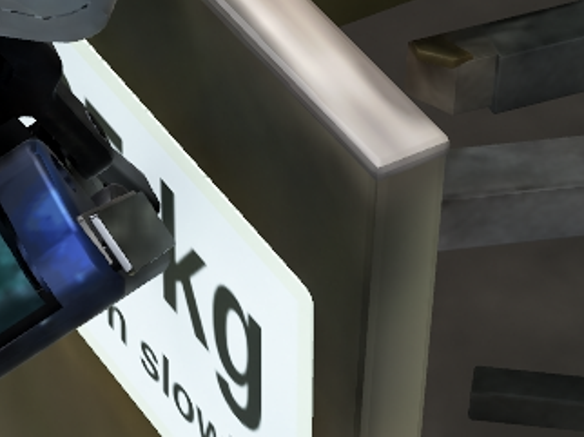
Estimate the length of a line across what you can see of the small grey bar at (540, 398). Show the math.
True size ≈ 1.4 cm
Edges: (538, 425), (543, 371)
Size in pixels = √((543 − 538)² + (425 − 371)²) = 54 px
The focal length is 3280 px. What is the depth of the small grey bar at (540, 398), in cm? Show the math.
Distance from the camera = focal length × true size ÷ size in pixels = 3280 × 1.4 ÷ 54 = 85.0 cm
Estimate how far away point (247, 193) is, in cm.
48.6
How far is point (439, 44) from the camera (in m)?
0.933
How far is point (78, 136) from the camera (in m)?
0.467
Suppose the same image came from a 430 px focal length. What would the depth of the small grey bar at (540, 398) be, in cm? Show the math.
Distance from the camera = focal length × true size ÷ size in pixels = 430 × 1.4 ÷ 54 = 11.1 cm
